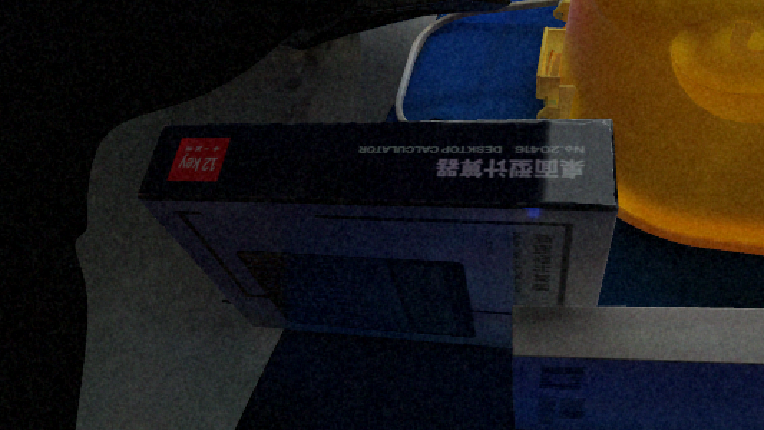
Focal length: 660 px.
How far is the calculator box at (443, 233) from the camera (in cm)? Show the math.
Real size ≈ 17.2 cm
Endpoints: (170, 233), (613, 233)
Apparent size = 613 − 170 = 443 px
Distance = focal length × real size / apparent size = 660 × 17.2 / 443 = 25.6 cm
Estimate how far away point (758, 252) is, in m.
0.314
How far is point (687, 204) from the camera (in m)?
0.315
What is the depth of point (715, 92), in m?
0.274
